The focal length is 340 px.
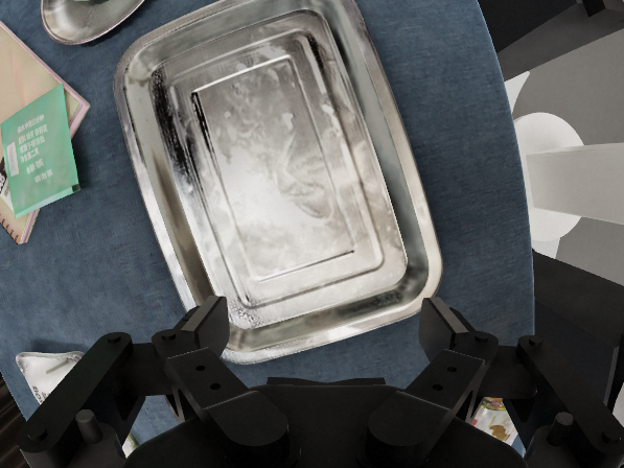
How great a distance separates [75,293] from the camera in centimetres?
25.0

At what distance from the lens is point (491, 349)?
0.091m

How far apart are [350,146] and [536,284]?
444 mm

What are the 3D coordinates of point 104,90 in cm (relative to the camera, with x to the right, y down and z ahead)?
(-16.7, -11.5, 22.3)

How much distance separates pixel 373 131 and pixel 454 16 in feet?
0.391

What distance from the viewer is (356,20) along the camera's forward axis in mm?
196

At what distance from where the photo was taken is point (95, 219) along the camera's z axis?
9.42 inches

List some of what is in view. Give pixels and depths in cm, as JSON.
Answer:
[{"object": "green packet", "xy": [44, 126], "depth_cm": 20.8}, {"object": "tray", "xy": [201, 100], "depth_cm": 22.4}]

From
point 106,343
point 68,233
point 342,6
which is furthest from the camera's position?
point 68,233

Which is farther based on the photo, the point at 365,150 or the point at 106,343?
the point at 365,150

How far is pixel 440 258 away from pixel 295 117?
0.138 metres

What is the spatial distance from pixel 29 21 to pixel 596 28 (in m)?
0.628

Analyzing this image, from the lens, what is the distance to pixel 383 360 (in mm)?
254

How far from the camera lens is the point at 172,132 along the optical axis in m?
0.227

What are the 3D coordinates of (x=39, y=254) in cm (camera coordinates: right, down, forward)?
(-25.1, 1.8, 24.5)

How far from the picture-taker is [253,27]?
21.4 cm

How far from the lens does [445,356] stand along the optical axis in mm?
81

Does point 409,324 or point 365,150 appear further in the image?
point 409,324
